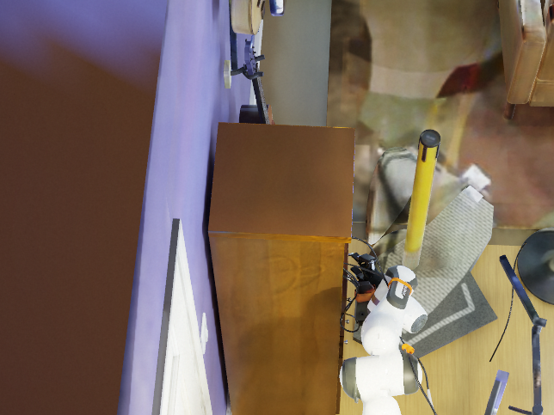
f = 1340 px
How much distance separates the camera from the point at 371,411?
About 3.51 metres.
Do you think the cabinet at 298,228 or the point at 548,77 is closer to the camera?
The cabinet at 298,228.
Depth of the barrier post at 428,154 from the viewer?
About 4.51 metres.
